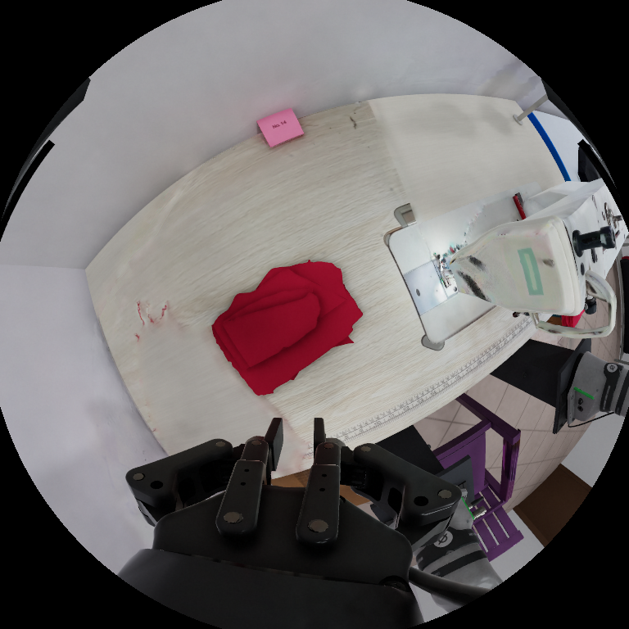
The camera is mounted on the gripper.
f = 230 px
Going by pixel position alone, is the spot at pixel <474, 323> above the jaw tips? Yes.
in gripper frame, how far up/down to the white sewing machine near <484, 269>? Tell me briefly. It's 127 millimeters up.
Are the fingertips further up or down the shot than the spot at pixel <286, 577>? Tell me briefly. In the shot, the fingertips appear further up.
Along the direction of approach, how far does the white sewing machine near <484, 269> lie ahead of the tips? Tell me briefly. About 24 millimeters.
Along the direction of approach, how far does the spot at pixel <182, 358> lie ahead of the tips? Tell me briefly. About 164 millimeters.
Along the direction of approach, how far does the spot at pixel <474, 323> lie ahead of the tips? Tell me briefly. About 157 millimeters.
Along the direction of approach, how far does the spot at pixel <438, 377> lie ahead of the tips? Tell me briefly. About 167 millimeters.
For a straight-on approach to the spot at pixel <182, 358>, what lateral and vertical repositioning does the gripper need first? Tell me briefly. About 199 millimeters to the left and 19 millimeters up.
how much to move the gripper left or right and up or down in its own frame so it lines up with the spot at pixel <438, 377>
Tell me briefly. It's 208 millimeters to the right and 11 millimeters down.
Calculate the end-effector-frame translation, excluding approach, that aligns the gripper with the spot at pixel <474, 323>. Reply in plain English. 272 millimeters to the right and 72 millimeters up to line up with the spot at pixel <474, 323>.
